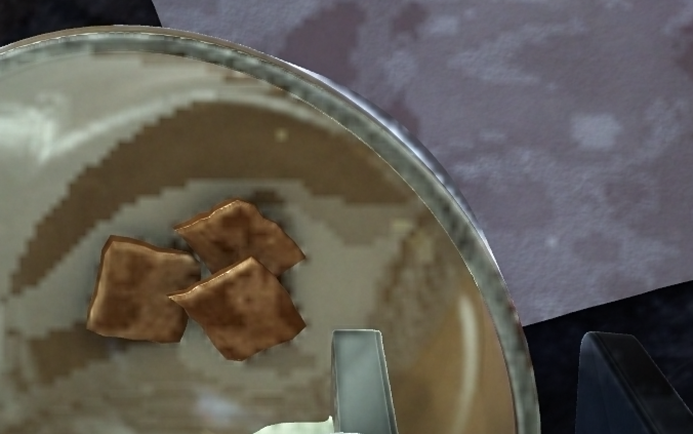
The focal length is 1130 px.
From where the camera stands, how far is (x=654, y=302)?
0.210m

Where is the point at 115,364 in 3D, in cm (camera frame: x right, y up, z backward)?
(-4.6, -3.0, -22.7)

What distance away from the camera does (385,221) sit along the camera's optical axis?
208 mm

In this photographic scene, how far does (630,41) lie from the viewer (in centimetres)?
19.4

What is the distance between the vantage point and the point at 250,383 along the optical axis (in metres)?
0.226

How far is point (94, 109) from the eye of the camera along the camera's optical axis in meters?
0.195

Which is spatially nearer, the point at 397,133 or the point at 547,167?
the point at 397,133

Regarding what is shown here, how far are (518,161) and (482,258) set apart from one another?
0.061 metres

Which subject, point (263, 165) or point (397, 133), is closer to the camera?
point (397, 133)

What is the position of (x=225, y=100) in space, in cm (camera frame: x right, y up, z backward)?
(-2.2, 2.1, -20.2)

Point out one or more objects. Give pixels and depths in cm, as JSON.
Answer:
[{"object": "cereal square", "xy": [145, 316], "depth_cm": 22.2}]

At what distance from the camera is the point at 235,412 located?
228 mm

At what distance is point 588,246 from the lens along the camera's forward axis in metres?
0.205

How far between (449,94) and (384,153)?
61 mm

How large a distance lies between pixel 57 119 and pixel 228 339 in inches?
2.23

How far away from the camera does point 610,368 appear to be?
0.155 meters

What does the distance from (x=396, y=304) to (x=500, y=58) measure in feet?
0.163

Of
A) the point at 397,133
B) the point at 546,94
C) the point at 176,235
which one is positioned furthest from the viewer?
the point at 176,235
